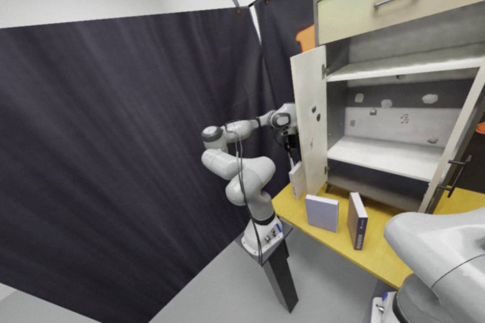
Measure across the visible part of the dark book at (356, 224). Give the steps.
Actual span ≈ 29.3 cm
Opposite edges: (354, 250), (359, 195)
Span in pixels = sqrt((359 - 354)^2 + (250 - 195)^2) = 55 px
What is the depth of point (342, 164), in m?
1.241
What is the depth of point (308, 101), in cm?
73.3
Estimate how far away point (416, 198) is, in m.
0.871
